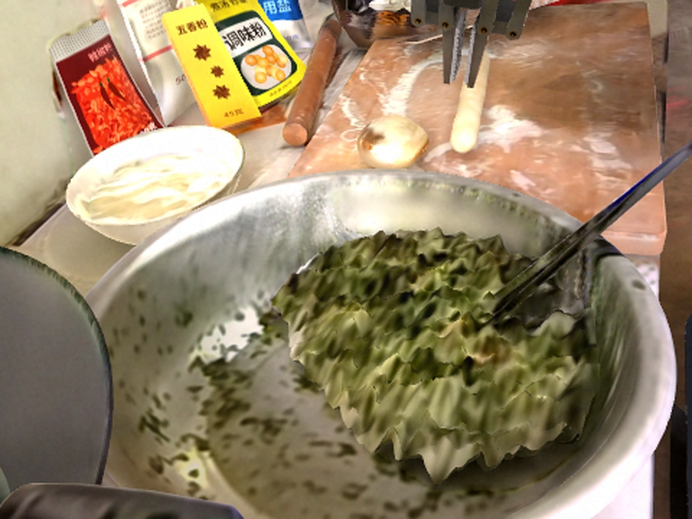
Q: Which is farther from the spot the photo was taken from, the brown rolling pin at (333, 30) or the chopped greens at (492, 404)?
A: The brown rolling pin.
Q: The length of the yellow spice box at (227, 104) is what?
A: 14.8cm.
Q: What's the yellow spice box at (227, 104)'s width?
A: 5.9cm.
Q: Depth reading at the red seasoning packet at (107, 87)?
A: 76.7cm.
